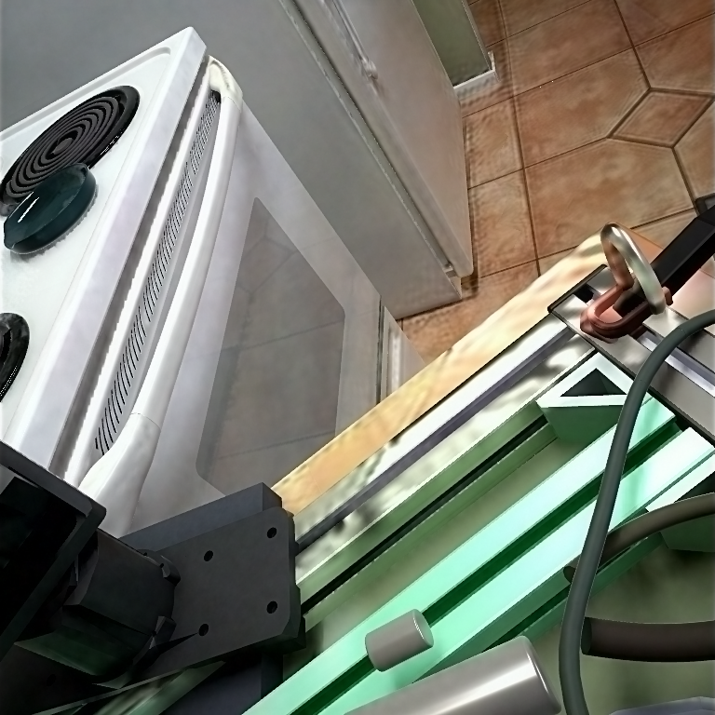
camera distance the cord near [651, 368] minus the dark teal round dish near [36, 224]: -53.3 cm
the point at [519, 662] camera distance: 22.9 cm
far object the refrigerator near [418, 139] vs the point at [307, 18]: the refrigerator near [418, 139]
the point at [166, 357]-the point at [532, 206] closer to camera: the point at [166, 357]
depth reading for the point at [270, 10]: 119.5 cm
